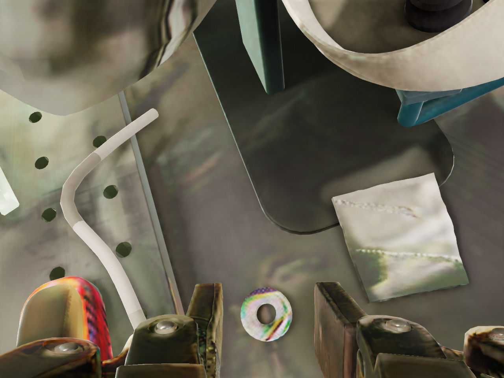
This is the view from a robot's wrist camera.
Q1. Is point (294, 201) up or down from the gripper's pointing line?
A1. Up.

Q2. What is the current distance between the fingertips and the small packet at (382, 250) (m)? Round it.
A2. 0.06 metres.

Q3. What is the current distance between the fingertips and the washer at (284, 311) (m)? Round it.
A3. 0.03 metres.

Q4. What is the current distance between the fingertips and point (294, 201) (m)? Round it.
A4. 0.06 metres.

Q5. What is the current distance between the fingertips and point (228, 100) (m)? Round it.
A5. 0.11 metres.

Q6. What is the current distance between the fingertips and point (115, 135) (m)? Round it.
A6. 0.10 metres.

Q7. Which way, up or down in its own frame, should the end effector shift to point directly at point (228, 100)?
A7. Up.

